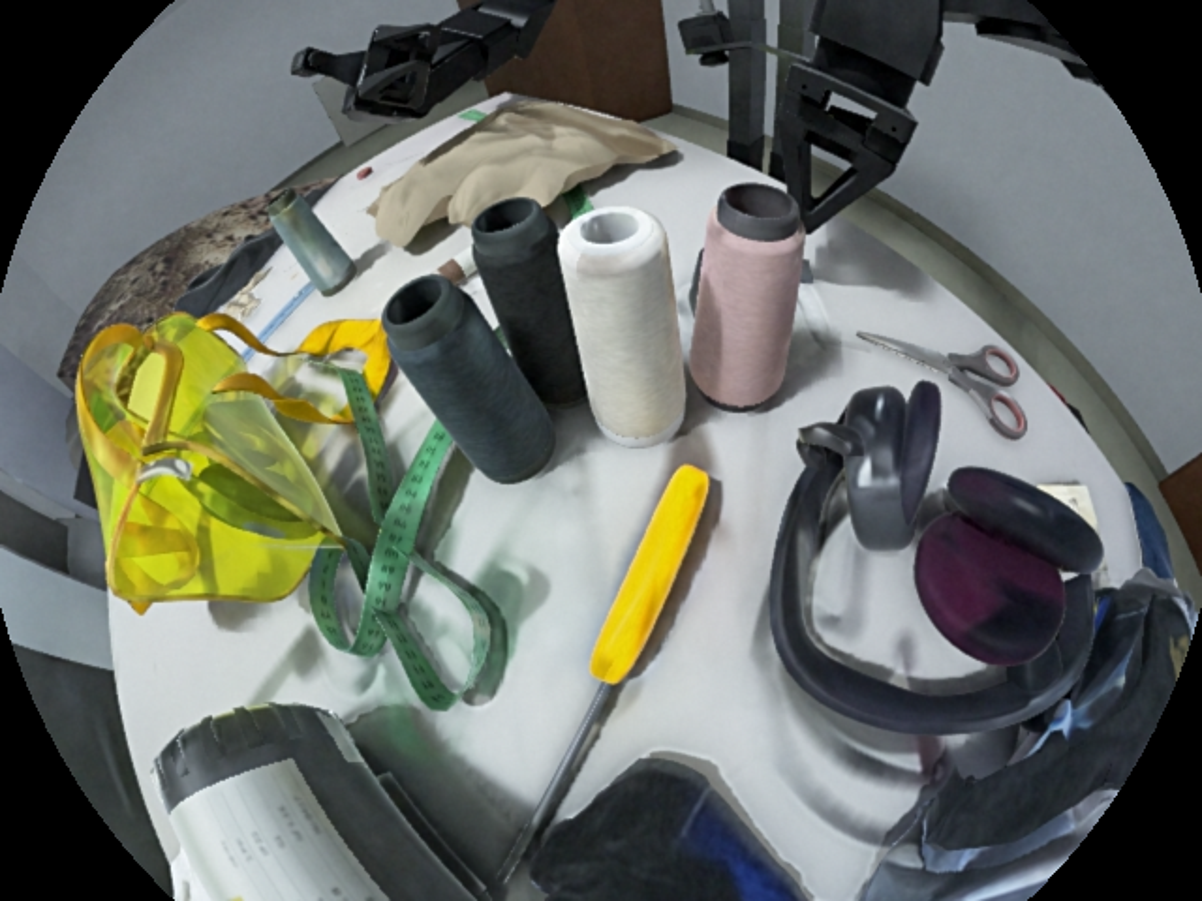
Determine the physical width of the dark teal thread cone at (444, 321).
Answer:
about 4.2 cm
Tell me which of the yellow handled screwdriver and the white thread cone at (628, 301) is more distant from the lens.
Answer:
the yellow handled screwdriver
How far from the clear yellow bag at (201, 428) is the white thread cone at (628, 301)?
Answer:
about 20.3 cm
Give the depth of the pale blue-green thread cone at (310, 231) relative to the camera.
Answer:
about 30.0 cm
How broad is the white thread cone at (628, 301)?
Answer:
about 4.2 cm
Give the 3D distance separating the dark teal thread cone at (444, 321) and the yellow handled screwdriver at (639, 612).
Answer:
about 13.6 cm
